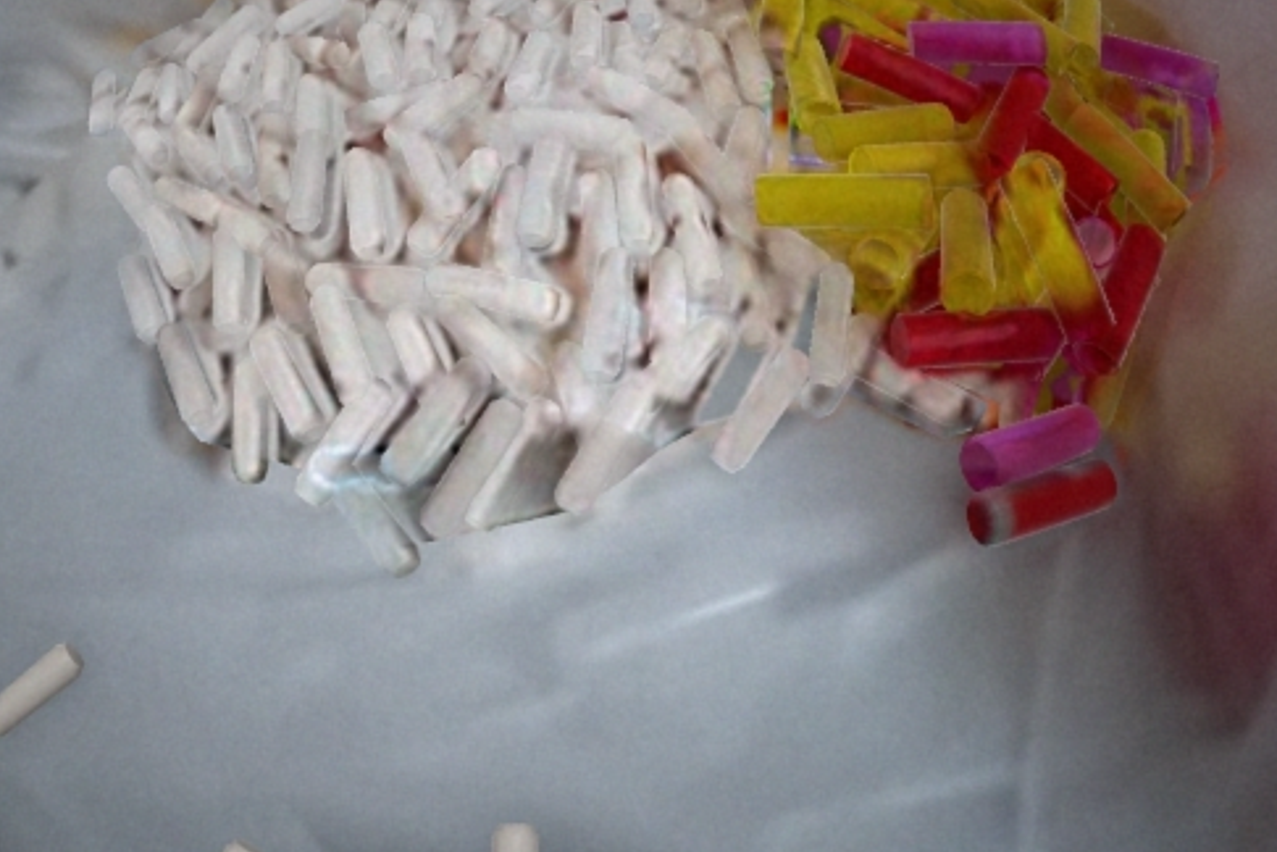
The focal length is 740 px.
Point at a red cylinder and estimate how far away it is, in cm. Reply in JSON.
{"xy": [913, 345], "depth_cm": 15.8}
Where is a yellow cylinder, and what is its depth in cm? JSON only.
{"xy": [907, 211], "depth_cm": 15.4}
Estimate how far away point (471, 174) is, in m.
0.172
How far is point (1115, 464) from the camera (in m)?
0.164
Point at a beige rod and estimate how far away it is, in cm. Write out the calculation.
Pixel: (424, 440)
Opposite edges: (388, 481), (483, 363)
Apparent span = √((483 − 388)² + (481 − 363)²) = 151 px
Actual span ≈ 3.2 cm
Distance = focal length × actual span ÷ apparent span = 740 × 3.2 ÷ 151 = 15.7 cm
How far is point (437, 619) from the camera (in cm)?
15.4
